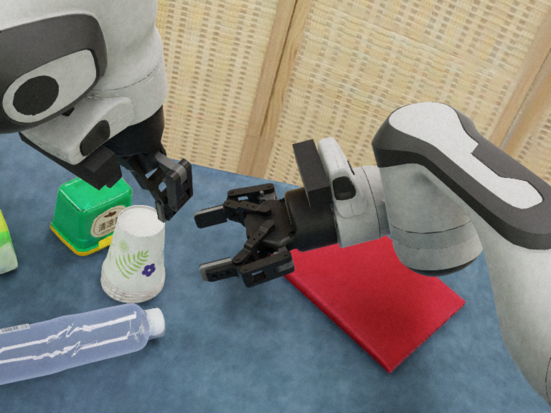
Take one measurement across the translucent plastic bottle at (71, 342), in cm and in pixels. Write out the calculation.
True size: about 5.3 cm
Edges: (66, 315), (76, 366)
Size in the image = sqrt((76 - 66)^2 + (366 - 315)^2) = 52 px
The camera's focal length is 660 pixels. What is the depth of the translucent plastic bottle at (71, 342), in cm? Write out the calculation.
Depth = focal length * true size / size in the image = 660 * 5.3 / 52 = 67.3 cm
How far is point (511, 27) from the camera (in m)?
1.033
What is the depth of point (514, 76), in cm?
106.6
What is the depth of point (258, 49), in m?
1.253
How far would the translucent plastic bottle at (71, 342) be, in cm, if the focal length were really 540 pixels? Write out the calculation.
Depth = focal length * true size / size in the image = 540 * 5.3 / 52 = 55.0 cm
